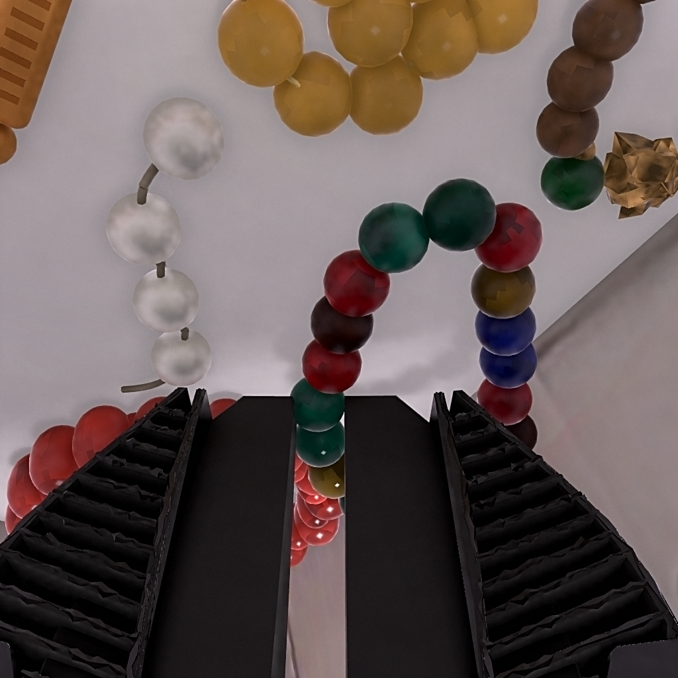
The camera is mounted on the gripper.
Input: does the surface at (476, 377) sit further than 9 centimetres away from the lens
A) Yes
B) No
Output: A
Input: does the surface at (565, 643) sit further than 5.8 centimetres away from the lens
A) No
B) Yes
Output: B
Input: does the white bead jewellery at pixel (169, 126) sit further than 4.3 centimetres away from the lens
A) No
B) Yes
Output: B
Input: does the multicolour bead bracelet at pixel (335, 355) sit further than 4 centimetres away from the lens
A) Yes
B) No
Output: A
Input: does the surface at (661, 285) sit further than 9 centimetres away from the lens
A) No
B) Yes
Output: B
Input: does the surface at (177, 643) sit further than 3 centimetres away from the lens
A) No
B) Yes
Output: B
